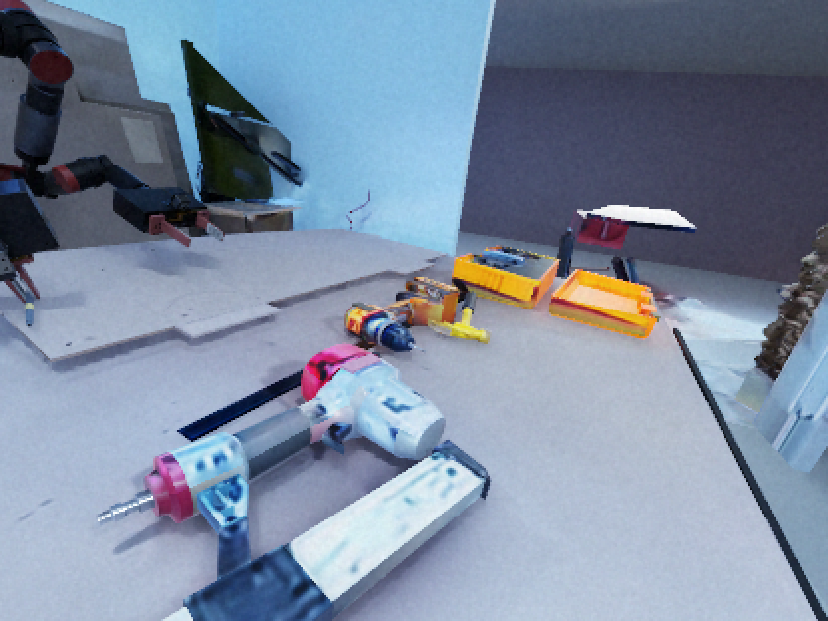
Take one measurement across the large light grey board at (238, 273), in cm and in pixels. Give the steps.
Physical span ≈ 110.9 cm
Edges: (2, 314), (414, 244)
Span in pixels = √((414 - 2)² + (314 - 244)²) = 418 px
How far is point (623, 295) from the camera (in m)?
1.12
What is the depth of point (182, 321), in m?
0.65
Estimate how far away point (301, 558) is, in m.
0.28
